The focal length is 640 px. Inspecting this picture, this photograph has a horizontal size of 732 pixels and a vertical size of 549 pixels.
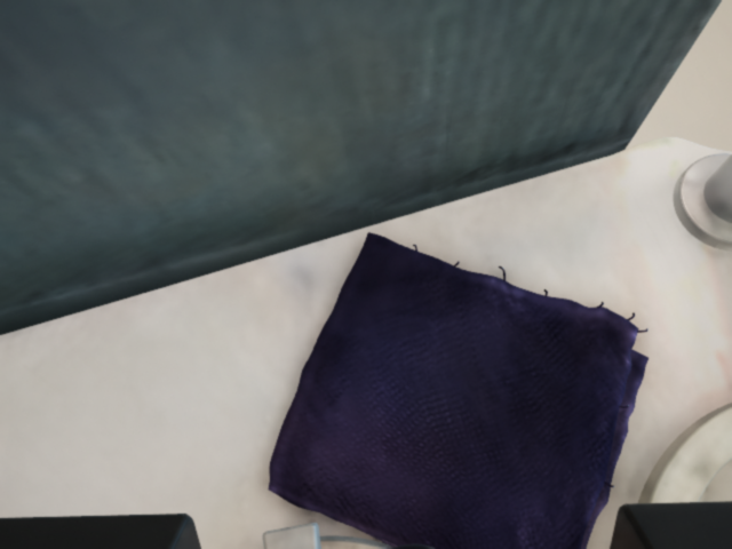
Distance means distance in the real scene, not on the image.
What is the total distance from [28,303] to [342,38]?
18.6cm

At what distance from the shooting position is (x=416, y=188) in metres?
0.258

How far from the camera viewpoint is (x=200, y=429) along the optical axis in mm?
235

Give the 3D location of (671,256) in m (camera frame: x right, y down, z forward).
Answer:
(0.119, -0.007, 0.248)

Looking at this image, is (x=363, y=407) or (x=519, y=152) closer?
(x=363, y=407)

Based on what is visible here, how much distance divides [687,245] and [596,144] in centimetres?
5.4

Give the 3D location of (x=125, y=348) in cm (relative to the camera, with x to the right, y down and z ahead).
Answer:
(-9.4, 2.9, 24.7)

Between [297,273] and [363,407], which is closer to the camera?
[363,407]

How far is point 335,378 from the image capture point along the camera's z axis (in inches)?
9.19

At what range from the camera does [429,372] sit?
0.763ft

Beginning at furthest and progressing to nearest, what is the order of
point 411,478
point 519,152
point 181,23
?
1. point 519,152
2. point 411,478
3. point 181,23

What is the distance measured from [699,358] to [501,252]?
0.268ft

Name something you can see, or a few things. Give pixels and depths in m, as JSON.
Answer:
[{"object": "purple cloth", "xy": [516, 419], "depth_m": 0.225}]

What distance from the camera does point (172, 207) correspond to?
0.730 ft

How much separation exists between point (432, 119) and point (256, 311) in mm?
100

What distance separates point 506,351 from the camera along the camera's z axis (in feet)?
0.766

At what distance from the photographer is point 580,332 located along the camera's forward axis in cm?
23.5

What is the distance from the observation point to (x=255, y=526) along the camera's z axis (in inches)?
8.74
